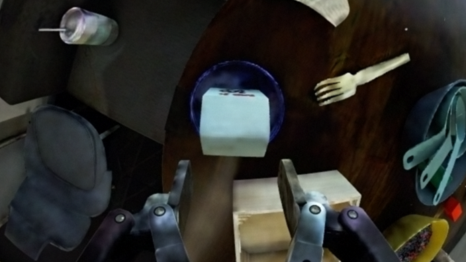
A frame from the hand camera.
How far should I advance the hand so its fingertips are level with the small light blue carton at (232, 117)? about 35 mm
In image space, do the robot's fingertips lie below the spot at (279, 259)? no
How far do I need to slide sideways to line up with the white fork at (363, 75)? right: 150 mm
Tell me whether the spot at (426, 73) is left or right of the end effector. right
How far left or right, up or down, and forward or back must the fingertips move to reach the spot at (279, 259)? right: 65 mm, then down: 200 mm, then forward: 28 mm
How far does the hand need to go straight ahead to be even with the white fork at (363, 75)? about 106 mm
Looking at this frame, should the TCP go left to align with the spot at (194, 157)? yes
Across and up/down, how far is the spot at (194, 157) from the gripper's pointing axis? left: 43 mm, then down: 59 mm
